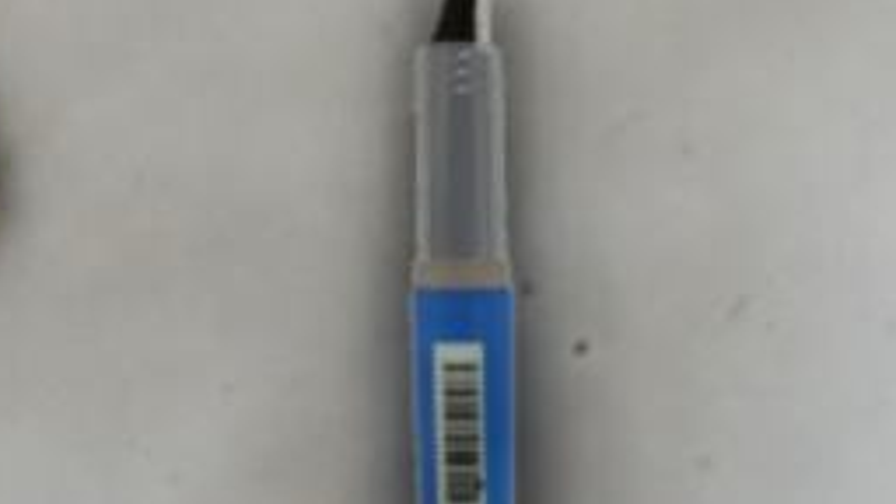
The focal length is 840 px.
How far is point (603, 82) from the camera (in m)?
0.101
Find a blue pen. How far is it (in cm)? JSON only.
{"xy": [470, 414], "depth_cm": 9.6}
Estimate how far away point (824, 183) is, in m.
0.102
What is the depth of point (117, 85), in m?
0.101
